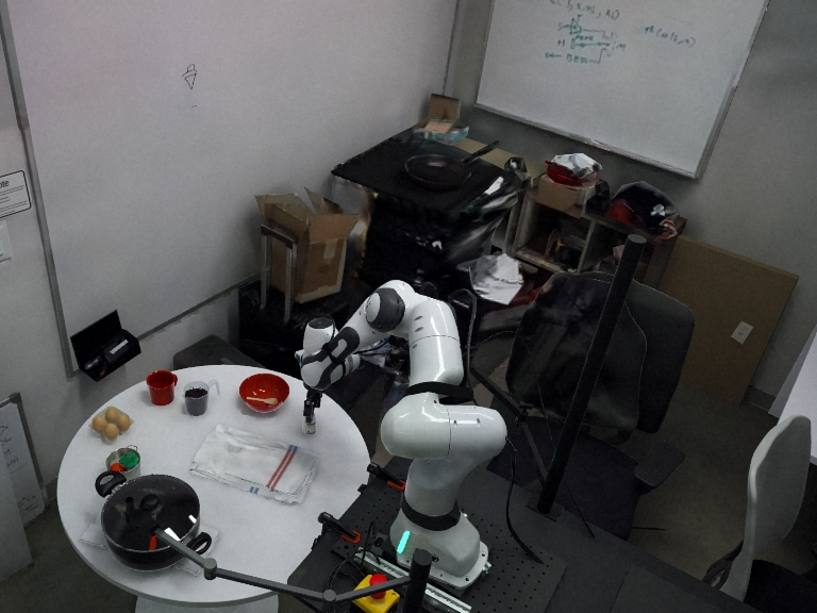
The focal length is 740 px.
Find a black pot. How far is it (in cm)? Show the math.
Location: (121, 554)
Opposite edges: (108, 549), (175, 563)
Size in pixels = √((175 − 108)² + (563 − 549)²) = 68 px
Real size ≈ 16.8 cm
Distance from the camera = focal length × real size ÷ size in pixels = 740 × 16.8 ÷ 68 = 182.8 cm
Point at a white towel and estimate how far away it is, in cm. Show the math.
Location: (256, 460)
Opposite edges: (202, 444), (311, 479)
Size in pixels = √((311 − 202)² + (479 − 444)²) = 114 px
Real size ≈ 35.1 cm
Distance from the camera = focal length × real size ÷ size in pixels = 740 × 35.1 ÷ 114 = 227.8 cm
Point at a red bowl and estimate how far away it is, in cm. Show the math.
Location: (276, 386)
Opposite edges: (239, 393), (289, 393)
Size in pixels = 289 − 239 = 50 px
Real size ≈ 15.9 cm
Distance from the camera = focal length × real size ÷ size in pixels = 740 × 15.9 ÷ 50 = 235.3 cm
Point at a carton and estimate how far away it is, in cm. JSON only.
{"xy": [309, 274], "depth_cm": 298.8}
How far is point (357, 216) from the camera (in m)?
2.922
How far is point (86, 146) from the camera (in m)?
2.335
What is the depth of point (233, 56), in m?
2.656
